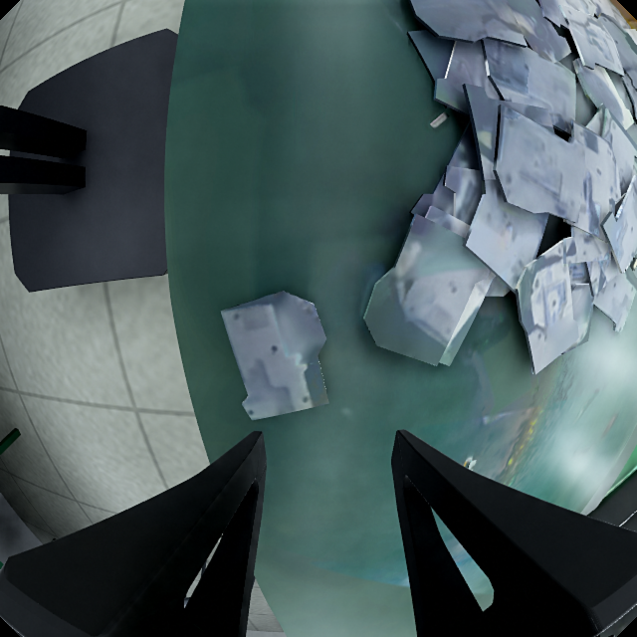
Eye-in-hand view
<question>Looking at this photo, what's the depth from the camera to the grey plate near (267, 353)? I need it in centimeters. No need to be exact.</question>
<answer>11 cm.</answer>
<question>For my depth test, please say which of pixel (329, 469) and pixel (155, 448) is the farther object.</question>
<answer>Pixel (155, 448).</answer>
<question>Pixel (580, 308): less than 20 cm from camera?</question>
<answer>Yes.</answer>
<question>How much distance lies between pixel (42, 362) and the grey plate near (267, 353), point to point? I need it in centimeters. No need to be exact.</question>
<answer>141 cm.</answer>
